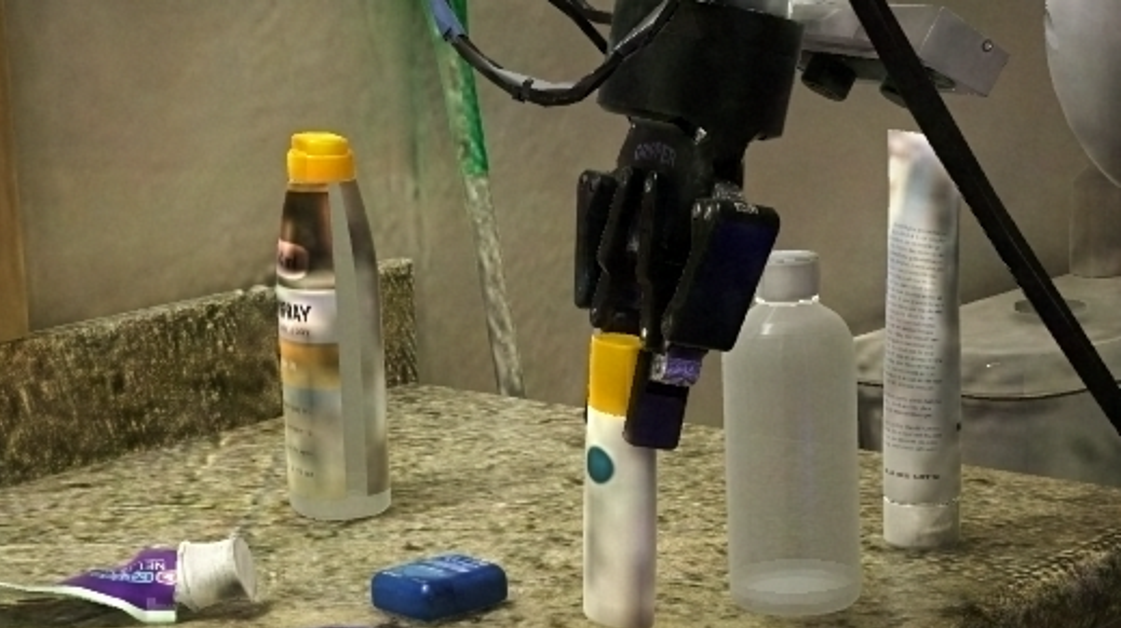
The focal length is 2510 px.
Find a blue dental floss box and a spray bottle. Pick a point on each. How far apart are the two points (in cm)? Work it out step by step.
Blue dental floss box: pixel (463, 579), depth: about 111.1 cm
Spray bottle: pixel (325, 251), depth: about 125.6 cm
Offset across the image: about 16.8 cm
Depth offset = 125.6 - 111.1 = 14.5 cm
Total distance = sqrt(offset across the image^2 + depth offset^2) = sqrt(16.8^2 + 14.5^2) = 22.2 cm
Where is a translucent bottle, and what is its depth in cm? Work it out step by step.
Pixel: (782, 447)
Edge pixels: (787, 298), (797, 616)
Size in pixels = sqrt((797 - 787)^2 + (616 - 298)^2) = 318 px
True size: about 13.8 cm
Depth = focal length * true size / size in pixels = 2510 * 13.8 / 318 = 108.9 cm
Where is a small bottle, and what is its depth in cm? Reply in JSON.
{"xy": [620, 514], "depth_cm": 98.4}
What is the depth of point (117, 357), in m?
1.43
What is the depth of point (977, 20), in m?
2.12
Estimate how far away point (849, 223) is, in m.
2.01
